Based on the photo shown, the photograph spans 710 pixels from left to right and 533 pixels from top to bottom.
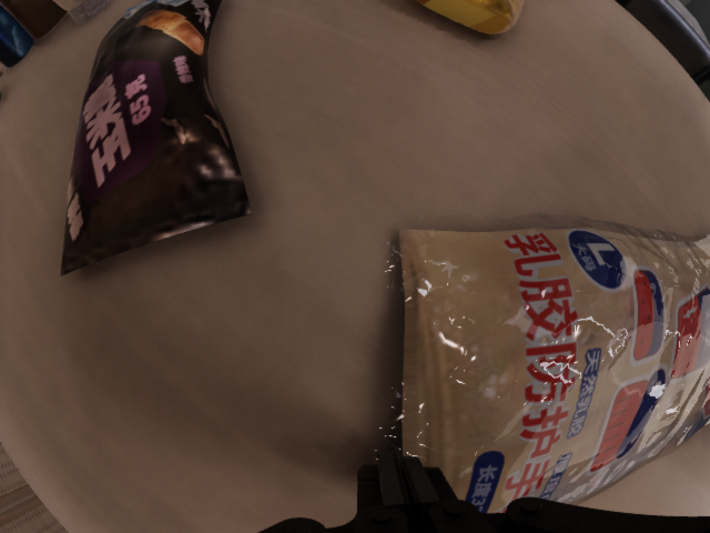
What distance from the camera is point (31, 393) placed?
3.88 inches

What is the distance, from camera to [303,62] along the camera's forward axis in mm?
129

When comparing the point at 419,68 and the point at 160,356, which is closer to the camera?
the point at 160,356

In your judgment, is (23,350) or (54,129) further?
(54,129)

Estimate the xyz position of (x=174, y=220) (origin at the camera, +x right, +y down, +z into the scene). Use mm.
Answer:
(-68, -17, 101)

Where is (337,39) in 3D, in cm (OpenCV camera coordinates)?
(-0.9, -11.9, 13.2)

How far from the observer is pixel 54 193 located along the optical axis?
0.116m

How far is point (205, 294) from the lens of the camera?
0.112 meters

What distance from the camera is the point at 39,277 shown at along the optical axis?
4.29 inches

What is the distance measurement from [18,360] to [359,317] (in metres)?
0.213

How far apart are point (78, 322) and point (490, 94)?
0.236m

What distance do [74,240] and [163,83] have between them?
7.8 cm

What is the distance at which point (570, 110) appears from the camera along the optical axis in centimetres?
13.2

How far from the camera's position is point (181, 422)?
0.104 meters

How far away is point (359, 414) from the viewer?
0.107 m

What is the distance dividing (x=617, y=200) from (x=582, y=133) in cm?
4.2
